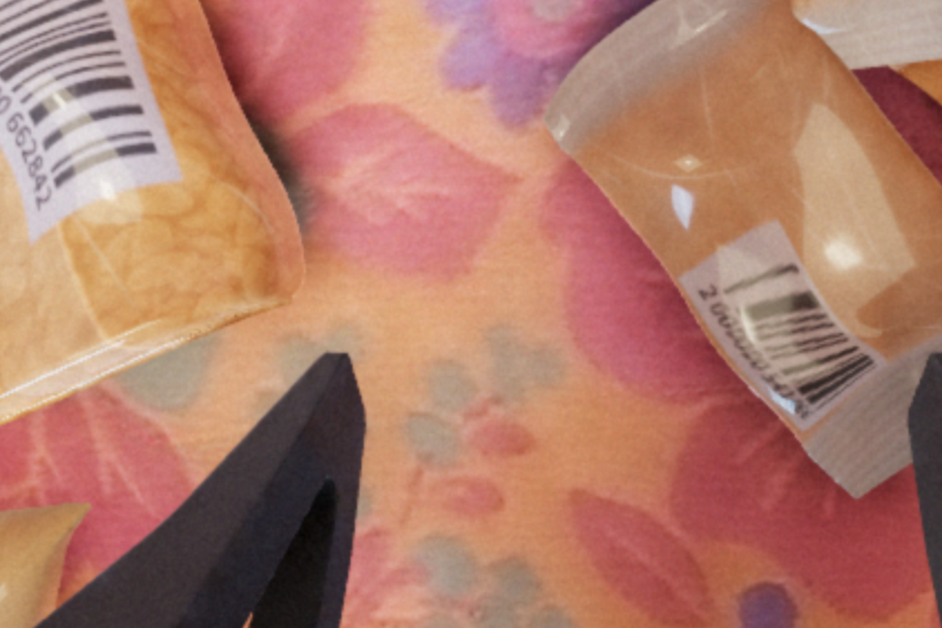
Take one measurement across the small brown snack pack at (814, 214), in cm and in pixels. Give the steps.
Physical size ~ 4.0 cm
Endpoints: (687, 306), (908, 147)
Apparent size = sqrt((908 - 687)**2 + (306 - 147)**2) = 272 px
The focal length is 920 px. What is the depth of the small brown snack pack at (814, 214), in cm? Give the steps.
Depth = focal length * physical size / apparent size = 920 * 4.0 / 272 = 13.5 cm
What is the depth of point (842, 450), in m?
0.150
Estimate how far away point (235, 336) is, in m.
0.158
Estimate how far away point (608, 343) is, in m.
0.157
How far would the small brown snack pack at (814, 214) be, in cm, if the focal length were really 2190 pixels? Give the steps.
Depth = focal length * physical size / apparent size = 2190 * 4.0 / 272 = 32.2 cm
